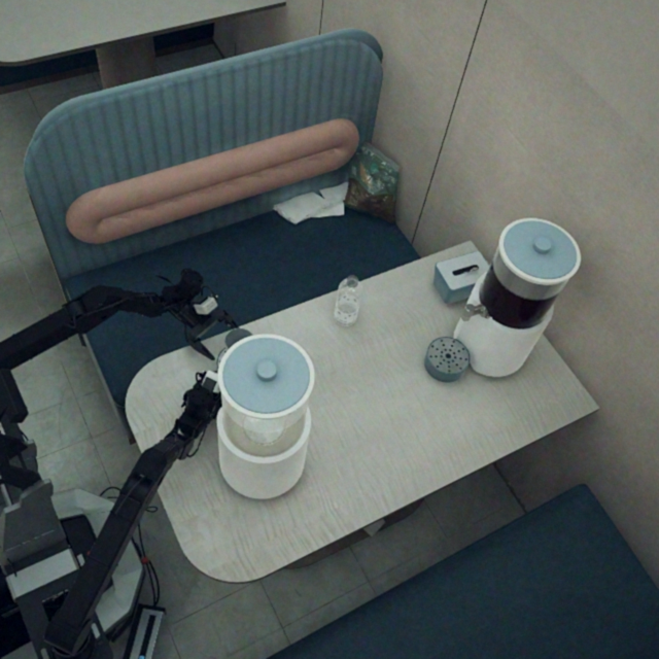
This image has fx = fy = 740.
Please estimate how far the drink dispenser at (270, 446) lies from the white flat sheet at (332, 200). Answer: 1.4 m
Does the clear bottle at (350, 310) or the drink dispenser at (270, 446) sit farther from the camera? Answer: the clear bottle
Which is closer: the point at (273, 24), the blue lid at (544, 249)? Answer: the blue lid at (544, 249)
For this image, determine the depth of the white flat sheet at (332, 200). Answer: 2.7 m
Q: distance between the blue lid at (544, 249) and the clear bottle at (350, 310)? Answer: 0.6 m
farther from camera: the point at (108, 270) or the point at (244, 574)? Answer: the point at (108, 270)
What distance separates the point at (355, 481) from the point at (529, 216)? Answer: 0.9 m
